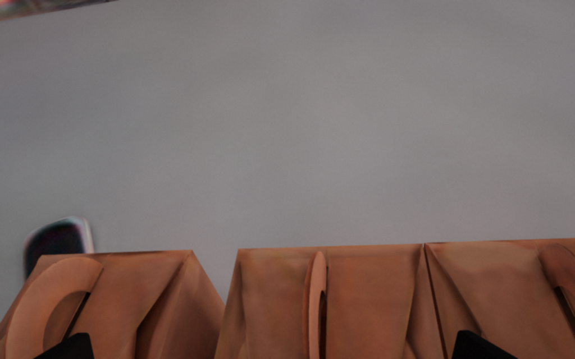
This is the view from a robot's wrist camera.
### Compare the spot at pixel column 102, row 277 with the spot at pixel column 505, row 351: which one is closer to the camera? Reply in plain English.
The spot at pixel column 102, row 277 and the spot at pixel column 505, row 351 differ in depth, and the closer of them is the spot at pixel column 505, row 351.

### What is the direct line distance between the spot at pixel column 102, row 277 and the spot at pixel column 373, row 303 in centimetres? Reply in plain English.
The segment joining the spot at pixel column 102, row 277 and the spot at pixel column 373, row 303 has a length of 14 centimeters.

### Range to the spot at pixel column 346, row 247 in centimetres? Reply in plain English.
The spot at pixel column 346, row 247 is at a depth of 19 centimeters.

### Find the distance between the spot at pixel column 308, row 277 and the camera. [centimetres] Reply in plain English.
The picture puts the spot at pixel column 308, row 277 at a depth of 15 centimeters.

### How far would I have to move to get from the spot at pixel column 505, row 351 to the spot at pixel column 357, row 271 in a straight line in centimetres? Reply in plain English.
distance from the spot at pixel column 505, row 351 to the spot at pixel column 357, row 271 is roughly 9 centimeters

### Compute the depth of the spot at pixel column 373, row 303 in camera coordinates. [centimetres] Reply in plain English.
The camera's distance to the spot at pixel column 373, row 303 comes out to 17 centimeters.

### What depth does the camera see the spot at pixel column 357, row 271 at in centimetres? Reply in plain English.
The spot at pixel column 357, row 271 lies at roughly 18 centimeters from the camera.

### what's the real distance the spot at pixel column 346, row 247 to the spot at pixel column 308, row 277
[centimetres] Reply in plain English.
Straight-line distance, the spot at pixel column 346, row 247 to the spot at pixel column 308, row 277: 5 centimeters.

